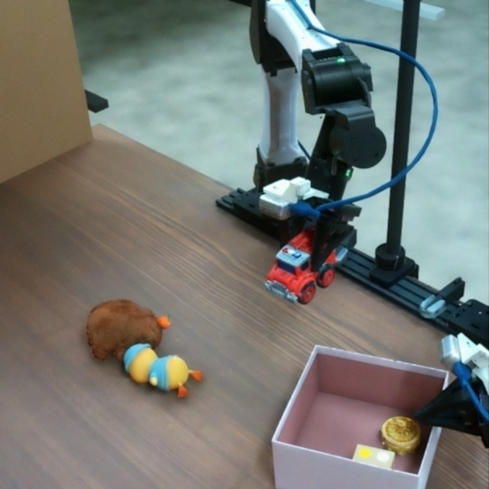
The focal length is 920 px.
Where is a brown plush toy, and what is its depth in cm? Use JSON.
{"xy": [105, 328], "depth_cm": 140.1}
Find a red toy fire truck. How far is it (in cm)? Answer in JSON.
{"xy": [294, 272], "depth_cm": 122.1}
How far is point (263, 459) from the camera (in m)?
1.26
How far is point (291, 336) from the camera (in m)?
1.46
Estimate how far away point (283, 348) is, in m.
1.44
